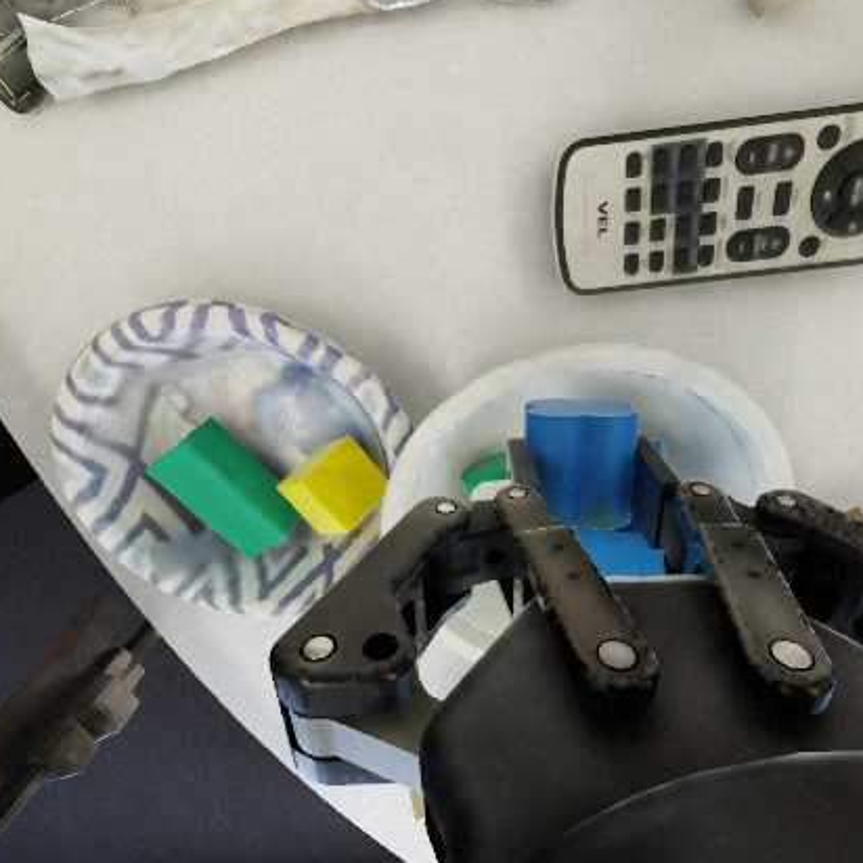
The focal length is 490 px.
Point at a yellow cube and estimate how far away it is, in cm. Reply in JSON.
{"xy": [334, 489], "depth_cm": 20.5}
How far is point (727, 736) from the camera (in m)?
0.07
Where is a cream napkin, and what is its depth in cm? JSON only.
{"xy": [223, 26], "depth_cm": 15.7}
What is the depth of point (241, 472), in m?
0.22
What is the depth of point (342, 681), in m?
0.08
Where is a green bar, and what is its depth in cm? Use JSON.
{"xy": [254, 505], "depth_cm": 22.1}
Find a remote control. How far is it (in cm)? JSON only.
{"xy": [851, 174], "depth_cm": 16.5}
